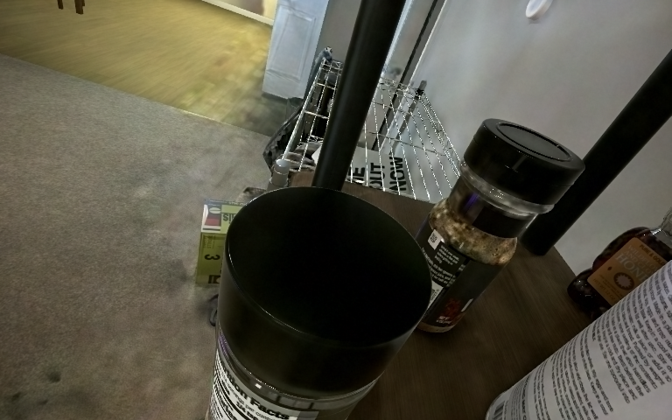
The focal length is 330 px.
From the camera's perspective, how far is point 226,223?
4.337 ft

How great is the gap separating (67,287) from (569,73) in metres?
1.640

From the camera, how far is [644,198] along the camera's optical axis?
15.30 inches

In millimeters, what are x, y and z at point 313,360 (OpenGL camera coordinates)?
(-5, -31, -68)

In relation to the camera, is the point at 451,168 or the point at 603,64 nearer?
the point at 603,64

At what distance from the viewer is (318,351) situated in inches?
2.60

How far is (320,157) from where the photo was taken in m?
0.288

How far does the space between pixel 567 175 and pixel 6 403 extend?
141.6cm

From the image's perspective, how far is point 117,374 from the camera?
106.9cm

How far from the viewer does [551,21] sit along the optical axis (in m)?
0.650

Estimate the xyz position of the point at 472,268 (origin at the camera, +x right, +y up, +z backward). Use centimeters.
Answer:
(7.5, -3.2, -18.2)

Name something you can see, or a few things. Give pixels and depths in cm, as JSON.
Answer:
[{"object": "spice jar", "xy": [464, 271], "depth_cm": 18.4}]

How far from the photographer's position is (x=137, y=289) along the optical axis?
1.312m

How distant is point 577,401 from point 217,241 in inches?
50.80

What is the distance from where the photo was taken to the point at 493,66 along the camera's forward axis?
2.710ft

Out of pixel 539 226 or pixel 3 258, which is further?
pixel 3 258

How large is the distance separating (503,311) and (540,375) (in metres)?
0.106

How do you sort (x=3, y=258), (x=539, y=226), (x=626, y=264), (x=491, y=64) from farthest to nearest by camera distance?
(x=3, y=258), (x=491, y=64), (x=539, y=226), (x=626, y=264)
